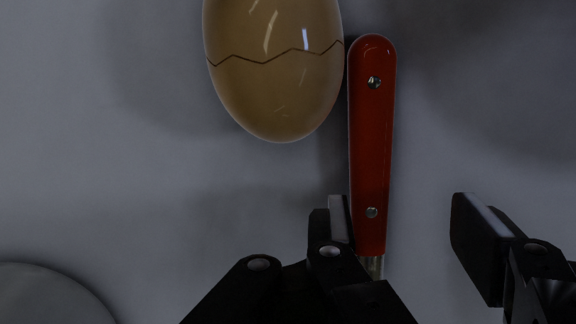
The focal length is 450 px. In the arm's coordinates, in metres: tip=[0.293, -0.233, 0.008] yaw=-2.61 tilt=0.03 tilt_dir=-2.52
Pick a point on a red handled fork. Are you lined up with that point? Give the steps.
Red handled fork: pixel (370, 79)
Spot straight below the gripper: (384, 193)
Offset right in the picture ~ -0.009 m
Offset up in the picture ~ 0.049 m
Picture right, in the arm's axes = (cos(yaw), sin(yaw)) = (cos(-2.61), sin(-2.61)) = (-0.862, -0.507)
Picture up, in the arm's axes = (-sin(yaw), cos(yaw)) = (0.507, -0.862)
Move = offset right * picture right + offset up * picture up = -0.009 * (-0.862, -0.507) + 0.049 * (0.507, -0.862) = (0.033, -0.038) m
New position = tip + move = (0.293, -0.233) + (0.033, -0.038) = (0.326, -0.271) m
Length of the move = sqrt(0.033**2 + (-0.038)**2) = 0.050 m
Lined up (within 0.02 m)? 0.050 >= 0.02, so no
